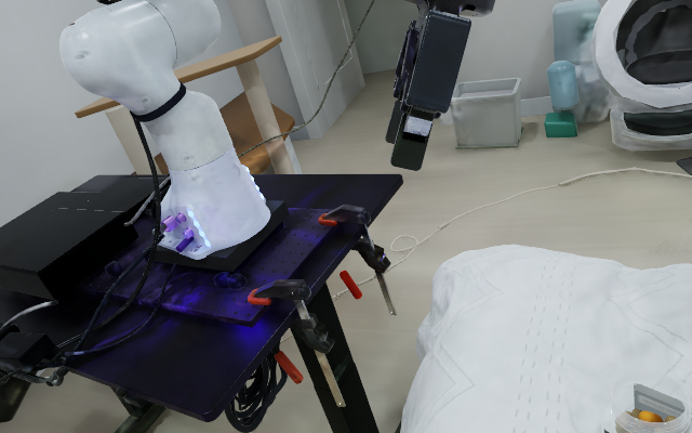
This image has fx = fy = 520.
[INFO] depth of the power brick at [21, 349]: 81.1 cm
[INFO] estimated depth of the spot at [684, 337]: 59.4 cm
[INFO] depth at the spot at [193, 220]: 84.0 cm
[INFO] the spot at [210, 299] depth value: 82.7 cm
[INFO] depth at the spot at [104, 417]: 177.8 cm
